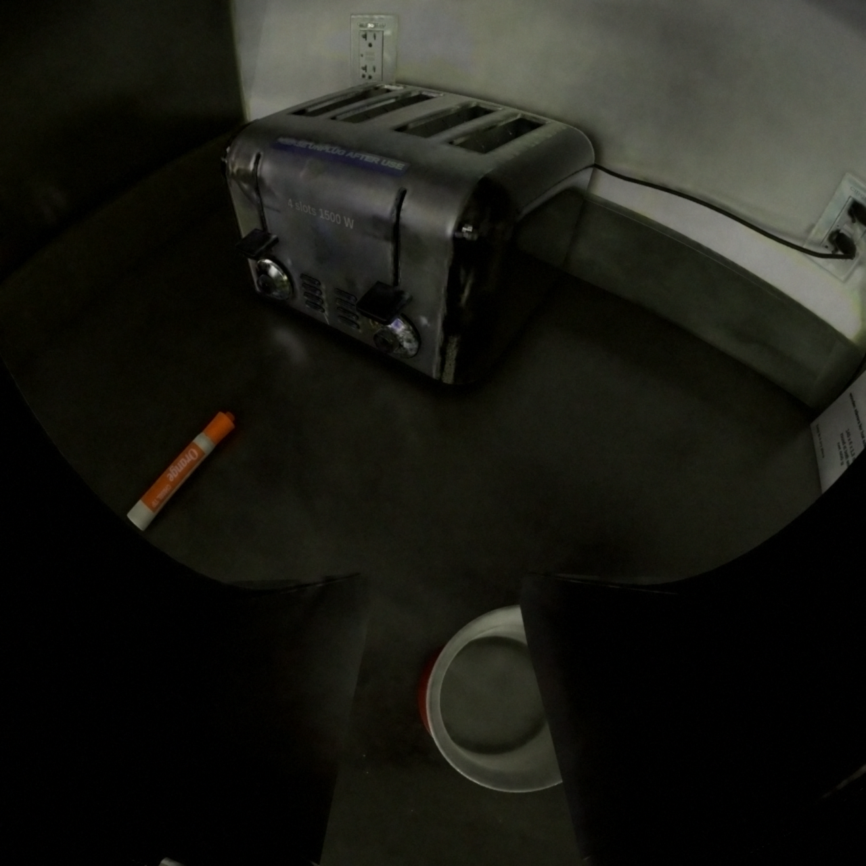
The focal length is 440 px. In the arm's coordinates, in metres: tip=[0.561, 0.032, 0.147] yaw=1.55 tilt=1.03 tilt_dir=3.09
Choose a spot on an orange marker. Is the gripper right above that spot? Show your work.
Orange marker: pixel (193, 459)
Spot straight below the gripper: (419, 646)
Error right in the image ≈ -0.181 m
Error up in the image ≈ 0.123 m
Image right, in the arm's axes = (cos(yaw), sin(yaw)) = (cos(1.55), sin(1.55)) = (0.021, 1.000)
Image up, in the arm's axes = (-sin(yaw), cos(yaw)) = (-1.000, 0.021)
Move = error right × image right + error up × image up = -0.181 × (0.021, 1.000) + 0.123 × (-1.000, 0.021) = (-0.127, -0.178) m
Target = tip + move = (0.561, 0.032) + (-0.127, -0.178) = (0.434, -0.146) m
Distance to move = √((-0.127)² + (-0.178)²) = 0.219 m
Lined up (within 0.02 m)? 0.219 ≥ 0.02, so no
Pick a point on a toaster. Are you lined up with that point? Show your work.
Toaster: pixel (354, 250)
Spot straight below the gripper: (419, 646)
Error right in the image ≈ -0.058 m
Error up in the image ≈ 0.250 m
Image right, in the arm's axes = (cos(yaw), sin(yaw)) = (cos(1.55), sin(1.55)) = (0.021, 1.000)
Image up, in the arm's axes = (-sin(yaw), cos(yaw)) = (-1.000, 0.021)
Move = error right × image right + error up × image up = -0.058 × (0.021, 1.000) + 0.250 × (-1.000, 0.021) = (-0.251, -0.053) m
Target = tip + move = (0.561, 0.032) + (-0.251, -0.053) = (0.310, -0.021) m
Distance to move = √((-0.251)² + (-0.053)²) = 0.257 m
Lined up (within 0.02 m)? 0.257 ≥ 0.02, so no
